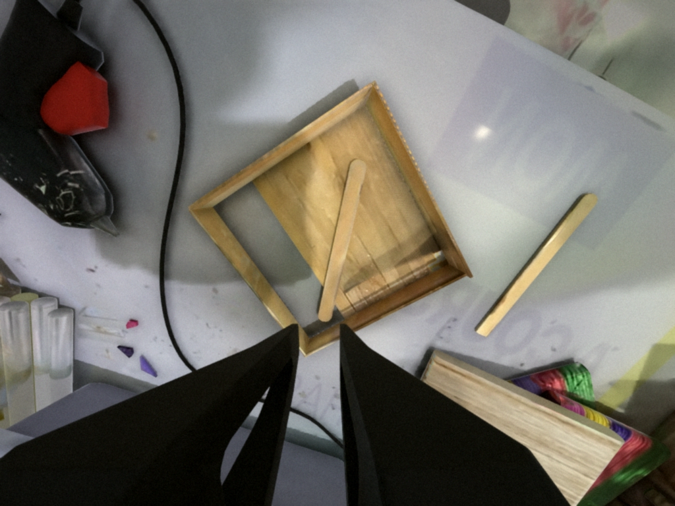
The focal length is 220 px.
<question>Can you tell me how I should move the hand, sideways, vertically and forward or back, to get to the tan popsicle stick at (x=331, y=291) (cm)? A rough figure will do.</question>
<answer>right by 0, up by 0, forward by 4</answer>
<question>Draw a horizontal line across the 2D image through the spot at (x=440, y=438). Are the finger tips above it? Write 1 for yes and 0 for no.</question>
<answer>1</answer>
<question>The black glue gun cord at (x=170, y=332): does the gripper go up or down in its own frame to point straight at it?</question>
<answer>down</answer>
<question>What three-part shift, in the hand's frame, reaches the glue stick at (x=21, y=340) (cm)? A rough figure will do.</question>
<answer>left by 19, down by 3, forward by 4</answer>
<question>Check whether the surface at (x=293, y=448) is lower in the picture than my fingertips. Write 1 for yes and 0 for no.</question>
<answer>1</answer>
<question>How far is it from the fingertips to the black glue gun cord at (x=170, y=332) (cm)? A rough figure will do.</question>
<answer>12</answer>
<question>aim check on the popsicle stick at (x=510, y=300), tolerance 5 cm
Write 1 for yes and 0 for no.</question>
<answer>0</answer>
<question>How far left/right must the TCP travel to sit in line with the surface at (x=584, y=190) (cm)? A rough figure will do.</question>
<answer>right by 15</answer>
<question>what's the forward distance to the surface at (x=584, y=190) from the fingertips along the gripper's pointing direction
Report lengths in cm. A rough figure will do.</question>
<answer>4</answer>
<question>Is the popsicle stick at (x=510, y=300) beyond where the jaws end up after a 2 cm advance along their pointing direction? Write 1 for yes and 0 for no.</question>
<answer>1</answer>
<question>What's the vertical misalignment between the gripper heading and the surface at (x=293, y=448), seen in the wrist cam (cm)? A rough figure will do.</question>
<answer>down by 14</answer>
